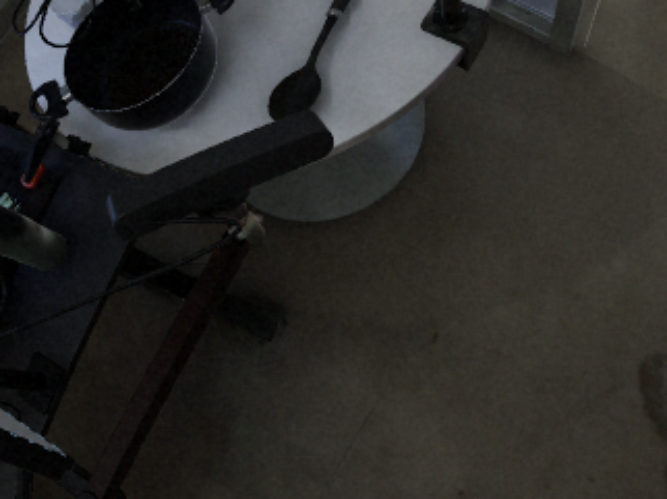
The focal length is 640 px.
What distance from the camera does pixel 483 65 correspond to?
1.722 m

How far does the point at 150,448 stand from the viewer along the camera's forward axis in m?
1.607

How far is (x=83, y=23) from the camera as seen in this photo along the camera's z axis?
96.8cm

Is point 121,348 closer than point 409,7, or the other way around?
point 409,7

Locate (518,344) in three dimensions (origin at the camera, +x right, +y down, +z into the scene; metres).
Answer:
(0.458, 0.229, 1.508)

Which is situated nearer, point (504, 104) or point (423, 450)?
point (423, 450)

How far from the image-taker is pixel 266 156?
1.509 ft

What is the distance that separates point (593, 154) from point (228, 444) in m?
1.233

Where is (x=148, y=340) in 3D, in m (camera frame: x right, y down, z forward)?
(-0.512, 0.244, 1.687)

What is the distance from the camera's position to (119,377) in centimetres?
167.5

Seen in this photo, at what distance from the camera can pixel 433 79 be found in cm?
93.4

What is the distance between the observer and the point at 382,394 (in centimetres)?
153.7

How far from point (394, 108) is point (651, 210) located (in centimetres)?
96.1

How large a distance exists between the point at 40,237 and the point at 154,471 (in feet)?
3.340

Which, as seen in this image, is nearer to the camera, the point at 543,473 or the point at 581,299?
the point at 543,473

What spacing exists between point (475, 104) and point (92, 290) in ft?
3.986

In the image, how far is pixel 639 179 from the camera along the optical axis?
5.119ft

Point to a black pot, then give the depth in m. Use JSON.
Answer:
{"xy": [110, 42], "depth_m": 1.041}
